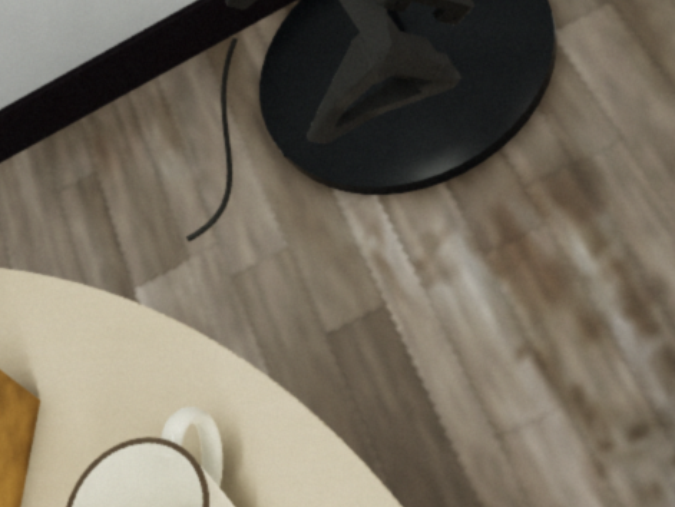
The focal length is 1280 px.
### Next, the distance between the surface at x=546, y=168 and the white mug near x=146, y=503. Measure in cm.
104 centimeters

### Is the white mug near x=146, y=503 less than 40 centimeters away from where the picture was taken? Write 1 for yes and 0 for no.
0

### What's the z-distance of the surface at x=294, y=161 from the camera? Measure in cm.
173 centimeters

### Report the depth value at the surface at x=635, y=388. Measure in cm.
145 centimeters

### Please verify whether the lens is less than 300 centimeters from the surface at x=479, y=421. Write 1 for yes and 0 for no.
1

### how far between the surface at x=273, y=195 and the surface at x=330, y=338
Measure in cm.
25 centimeters

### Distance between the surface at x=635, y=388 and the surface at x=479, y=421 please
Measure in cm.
18 centimeters

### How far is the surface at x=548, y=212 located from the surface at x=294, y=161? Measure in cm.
35 centimeters

